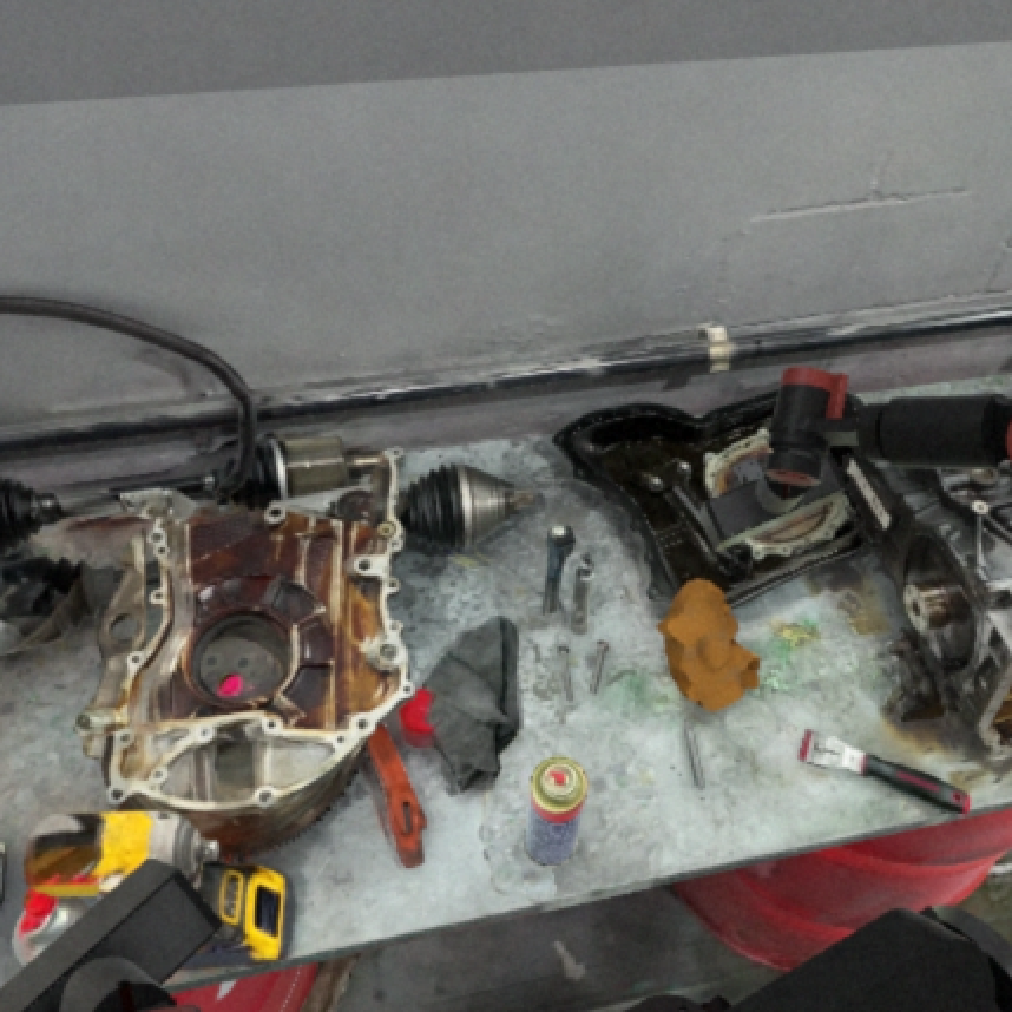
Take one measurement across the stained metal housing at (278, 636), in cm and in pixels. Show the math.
Actual size ~ 29.2 cm
Edges: (104, 660), (398, 620)
Size in pixels = sqrt((398 - 104)**2 + (660 - 620)**2) = 297 px
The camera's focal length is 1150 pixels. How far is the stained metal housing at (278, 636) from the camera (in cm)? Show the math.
Depth = focal length * actual size / size in pixels = 1150 * 29.2 / 297 = 113.1 cm
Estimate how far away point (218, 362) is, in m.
1.257
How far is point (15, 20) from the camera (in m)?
0.959
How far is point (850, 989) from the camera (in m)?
0.484
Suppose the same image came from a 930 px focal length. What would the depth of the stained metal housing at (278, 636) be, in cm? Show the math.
Depth = focal length * actual size / size in pixels = 930 * 29.2 / 297 = 91.4 cm
